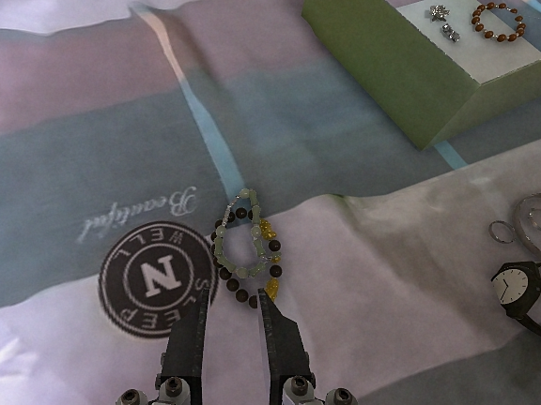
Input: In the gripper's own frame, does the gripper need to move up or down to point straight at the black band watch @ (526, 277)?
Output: down
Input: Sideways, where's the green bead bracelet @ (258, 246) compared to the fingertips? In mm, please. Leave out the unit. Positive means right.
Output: 19
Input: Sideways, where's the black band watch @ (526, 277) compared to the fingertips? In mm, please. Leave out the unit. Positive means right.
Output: 187
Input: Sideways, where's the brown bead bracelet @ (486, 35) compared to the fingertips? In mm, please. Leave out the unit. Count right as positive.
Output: 268
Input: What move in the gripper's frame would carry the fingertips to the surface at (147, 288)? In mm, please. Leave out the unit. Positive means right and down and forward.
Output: -59, 31, 48
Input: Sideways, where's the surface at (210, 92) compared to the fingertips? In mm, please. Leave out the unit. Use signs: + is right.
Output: -19
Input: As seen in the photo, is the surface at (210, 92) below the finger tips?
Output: no
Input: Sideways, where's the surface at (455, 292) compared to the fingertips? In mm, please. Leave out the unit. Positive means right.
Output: 145
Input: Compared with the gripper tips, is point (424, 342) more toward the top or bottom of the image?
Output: bottom
